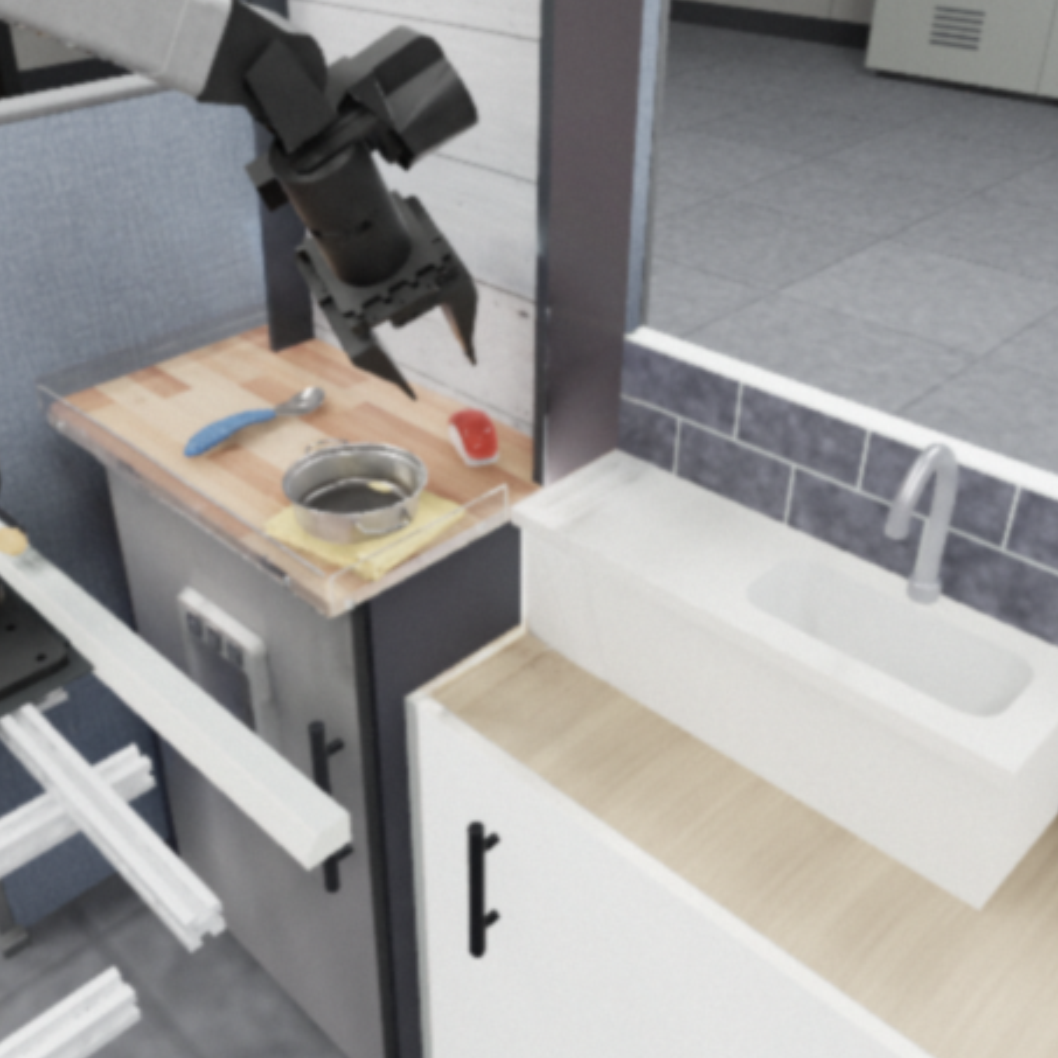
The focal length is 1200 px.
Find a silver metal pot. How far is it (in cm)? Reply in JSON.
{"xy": [332, 479], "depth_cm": 87.5}
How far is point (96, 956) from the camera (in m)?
1.247
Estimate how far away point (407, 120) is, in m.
0.698
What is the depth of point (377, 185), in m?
0.724
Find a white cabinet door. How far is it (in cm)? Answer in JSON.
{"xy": [585, 958], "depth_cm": 81.4}
